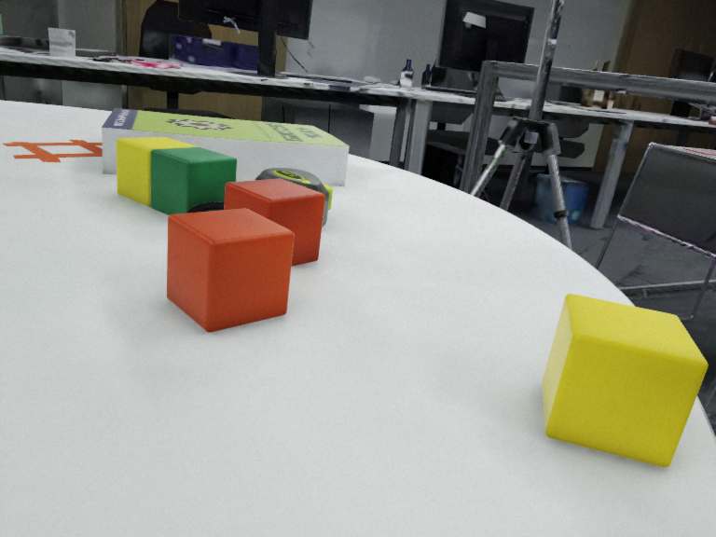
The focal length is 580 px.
<question>Could you estimate how much farther the green cube seen at <187, 172> is from the camera than the spot at pixel <311, 357>? Roughly is fine.</question>
<answer>16 centimetres</answer>
<question>Could you estimate how much farther the spot at pixel <556, 343> is from the camera than the spot at pixel <708, 512>? Roughly is fine.</question>
<answer>5 centimetres</answer>
<question>Could you estimate how much farther the spot at pixel <172, 180> is from the camera than the yellow cube seen at <592, 403>? Roughly is fine.</question>
<answer>22 centimetres</answer>
